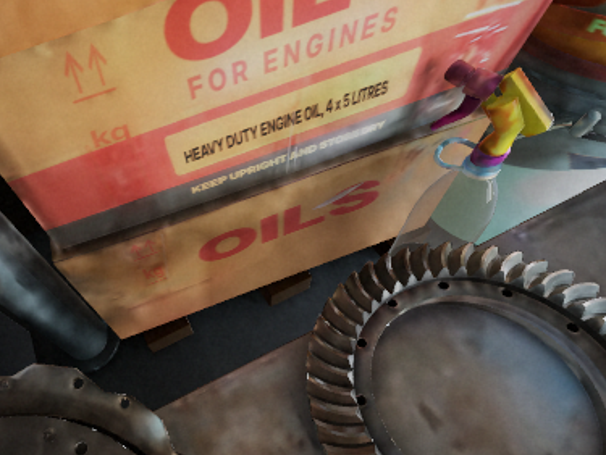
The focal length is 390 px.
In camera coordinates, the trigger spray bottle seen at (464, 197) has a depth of 570 mm.
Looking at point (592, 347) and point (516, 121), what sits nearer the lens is point (592, 347).
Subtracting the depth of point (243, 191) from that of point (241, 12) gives -178 mm.
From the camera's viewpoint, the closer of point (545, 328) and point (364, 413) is point (364, 413).
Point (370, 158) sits 594 mm from the camera.
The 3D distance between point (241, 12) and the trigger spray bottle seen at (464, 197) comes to 358 mm.
